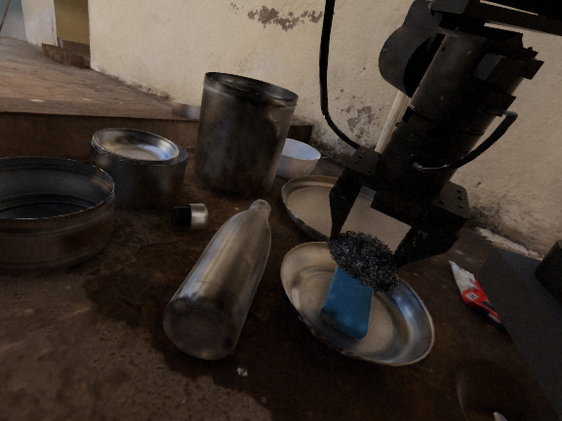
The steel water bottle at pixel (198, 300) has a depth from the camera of 21.8 cm.
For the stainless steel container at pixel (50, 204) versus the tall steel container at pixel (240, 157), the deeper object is the tall steel container.
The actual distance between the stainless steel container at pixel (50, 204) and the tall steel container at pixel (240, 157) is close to 28.6 cm.
